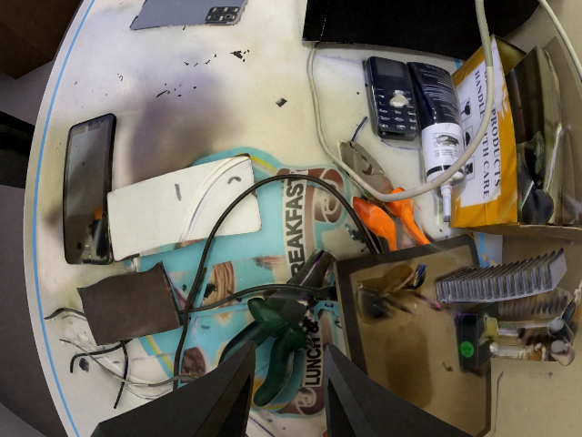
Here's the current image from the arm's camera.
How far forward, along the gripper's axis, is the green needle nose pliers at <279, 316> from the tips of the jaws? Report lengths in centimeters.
10.4 cm.
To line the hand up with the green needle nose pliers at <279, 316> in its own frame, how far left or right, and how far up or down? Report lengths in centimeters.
1.2 cm left; 5.1 cm down.
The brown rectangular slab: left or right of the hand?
Left.
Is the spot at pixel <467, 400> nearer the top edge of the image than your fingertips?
No.
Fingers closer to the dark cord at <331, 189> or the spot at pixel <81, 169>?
The dark cord at <331, 189>.
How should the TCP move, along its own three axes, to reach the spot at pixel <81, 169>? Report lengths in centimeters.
23.8 cm left; 8.0 cm up; 14.4 cm forward.
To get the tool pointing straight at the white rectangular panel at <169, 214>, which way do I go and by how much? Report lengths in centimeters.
11.5 cm left; 3.0 cm up.
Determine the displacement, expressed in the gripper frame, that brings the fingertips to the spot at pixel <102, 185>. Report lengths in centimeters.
20.1 cm left; 6.1 cm up; 14.0 cm forward.
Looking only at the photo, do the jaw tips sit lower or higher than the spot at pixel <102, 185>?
Lower.
